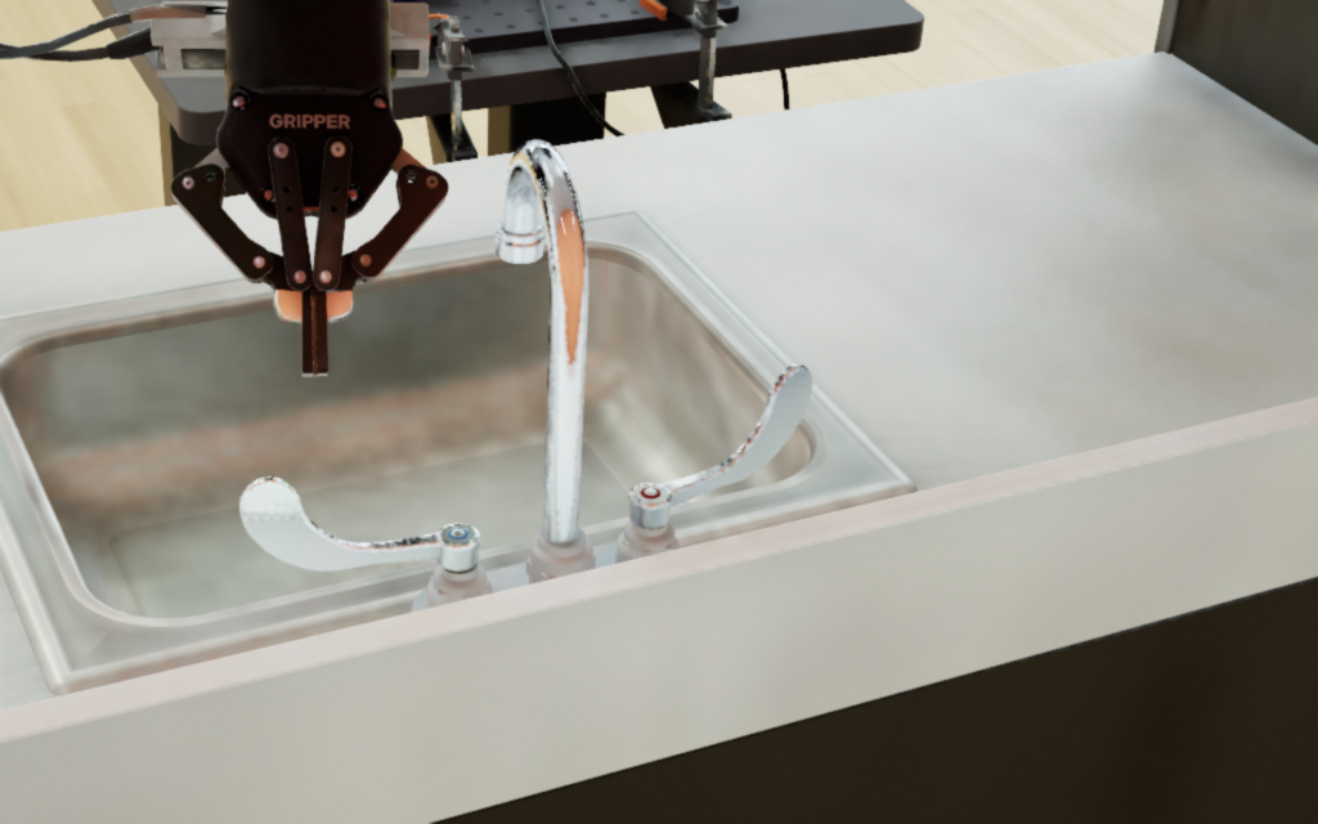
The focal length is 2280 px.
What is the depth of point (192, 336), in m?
1.397
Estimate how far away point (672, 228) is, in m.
1.522
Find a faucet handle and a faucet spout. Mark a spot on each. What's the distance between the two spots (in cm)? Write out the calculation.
Faucet handle: at (457, 543), depth ~ 108.8 cm
Faucet spout: at (551, 189), depth ~ 103.3 cm
Gap in the image plane ~ 17.0 cm
Depth gap = 108.8 - 103.3 = 5.5 cm
Distance = sqrt(gap in the image plane**2 + depth gap**2) = sqrt(17.0**2 + 5.5**2) = 17.9 cm
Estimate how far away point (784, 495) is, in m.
1.251
